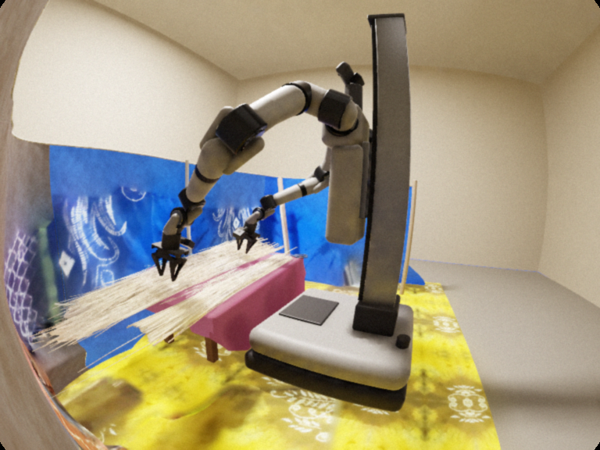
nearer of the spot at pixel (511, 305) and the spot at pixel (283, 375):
The spot at pixel (283, 375).
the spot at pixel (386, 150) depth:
0.668 meters.
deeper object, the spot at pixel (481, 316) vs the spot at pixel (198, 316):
The spot at pixel (481, 316).
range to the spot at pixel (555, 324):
0.871 meters.
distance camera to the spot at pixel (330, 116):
0.588 meters.
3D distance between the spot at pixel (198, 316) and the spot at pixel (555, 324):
1.813 meters.
